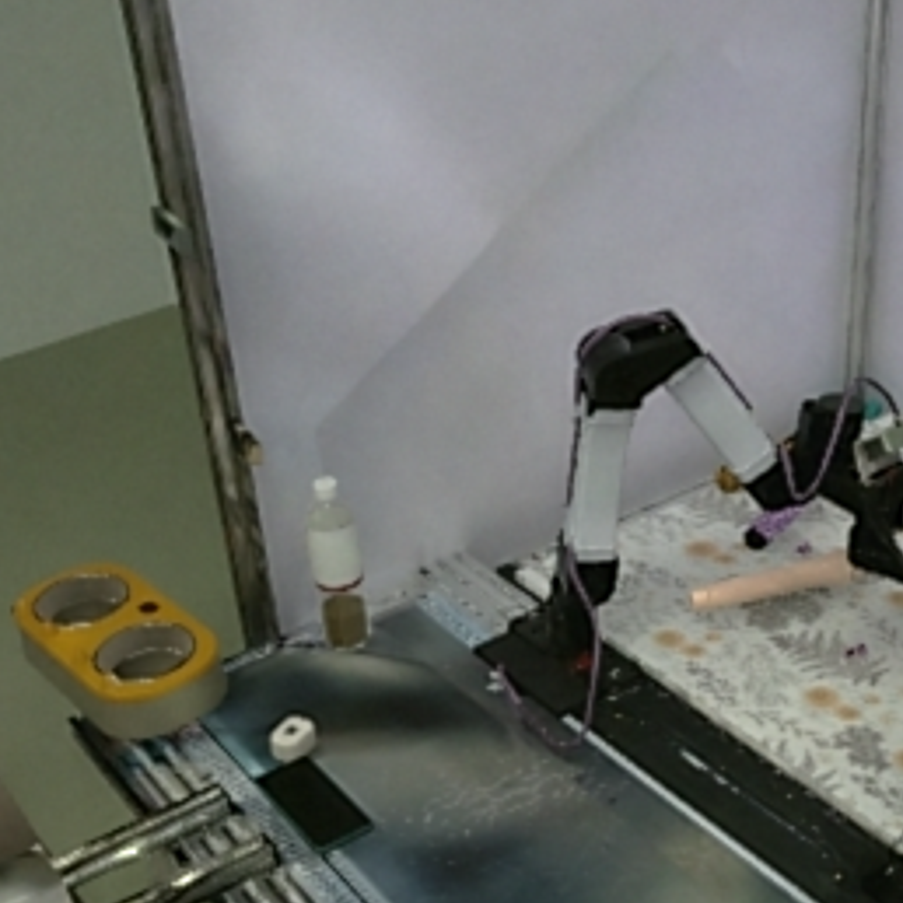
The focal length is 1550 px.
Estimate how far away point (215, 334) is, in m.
1.82
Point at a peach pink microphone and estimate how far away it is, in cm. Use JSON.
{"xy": [827, 568], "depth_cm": 199.0}
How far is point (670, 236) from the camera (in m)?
2.14
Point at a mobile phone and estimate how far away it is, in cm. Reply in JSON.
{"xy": [299, 785], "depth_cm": 178.0}
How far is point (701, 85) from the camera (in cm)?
205.0
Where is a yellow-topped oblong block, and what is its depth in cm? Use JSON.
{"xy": [159, 684], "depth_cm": 188.2}
